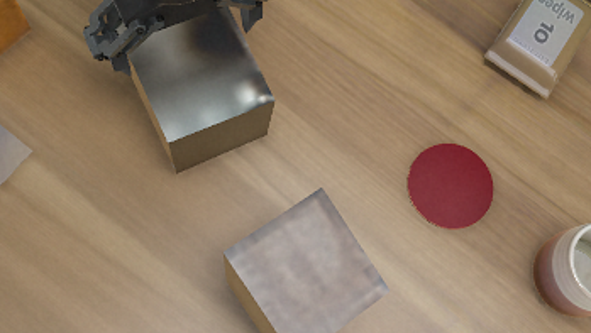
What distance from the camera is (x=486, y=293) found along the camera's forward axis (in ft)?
2.34

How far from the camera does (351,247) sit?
0.57 metres

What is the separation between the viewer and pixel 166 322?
684mm

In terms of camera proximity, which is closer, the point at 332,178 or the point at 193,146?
the point at 193,146

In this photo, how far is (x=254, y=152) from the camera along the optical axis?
2.409 feet

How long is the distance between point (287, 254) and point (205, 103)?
0.518 ft

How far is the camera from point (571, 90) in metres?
0.78

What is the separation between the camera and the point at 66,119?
28.70 inches

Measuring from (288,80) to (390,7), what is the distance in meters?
0.14

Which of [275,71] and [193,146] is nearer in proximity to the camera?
[193,146]

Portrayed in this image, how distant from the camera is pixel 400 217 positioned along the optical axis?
2.388 feet

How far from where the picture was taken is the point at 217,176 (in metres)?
0.72

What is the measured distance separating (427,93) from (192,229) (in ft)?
0.88

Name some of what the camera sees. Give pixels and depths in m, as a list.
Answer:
- upright box (292, 259): 0.562 m

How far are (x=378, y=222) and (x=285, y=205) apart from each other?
90 mm

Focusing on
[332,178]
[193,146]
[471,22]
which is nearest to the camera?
[193,146]

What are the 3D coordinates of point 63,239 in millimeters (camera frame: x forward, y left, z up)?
(698, 205, -65)

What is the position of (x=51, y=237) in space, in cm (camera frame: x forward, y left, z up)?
(69.8, 21.5, -6.3)
